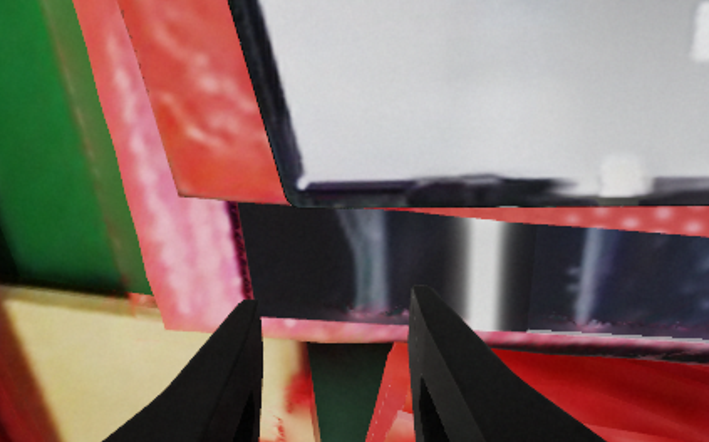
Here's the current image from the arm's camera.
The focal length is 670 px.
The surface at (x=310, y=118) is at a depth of 5.8in.
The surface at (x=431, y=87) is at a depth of 5.4in.
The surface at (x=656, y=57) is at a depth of 4.9in.
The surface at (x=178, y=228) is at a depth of 8.4in.
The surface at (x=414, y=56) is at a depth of 5.2in.
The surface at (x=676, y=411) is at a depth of 9.6in.
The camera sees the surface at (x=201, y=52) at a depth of 6.0in.
